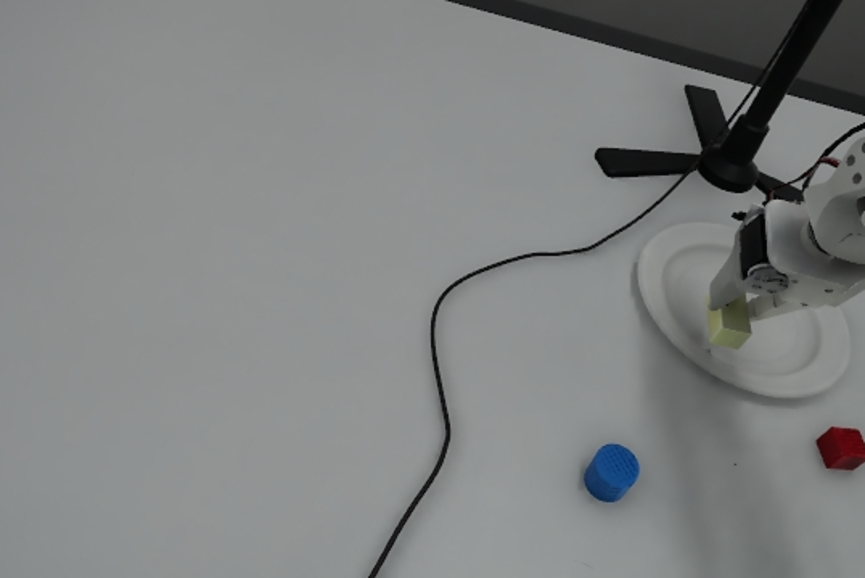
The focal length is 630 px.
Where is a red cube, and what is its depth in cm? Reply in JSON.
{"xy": [846, 441], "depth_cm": 40.4}
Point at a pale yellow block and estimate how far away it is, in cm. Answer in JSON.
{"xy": [738, 329], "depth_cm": 40.4}
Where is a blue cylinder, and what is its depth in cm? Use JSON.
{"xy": [619, 462], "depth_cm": 35.8}
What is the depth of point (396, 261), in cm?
45.5
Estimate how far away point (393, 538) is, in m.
0.317
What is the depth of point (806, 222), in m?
0.349
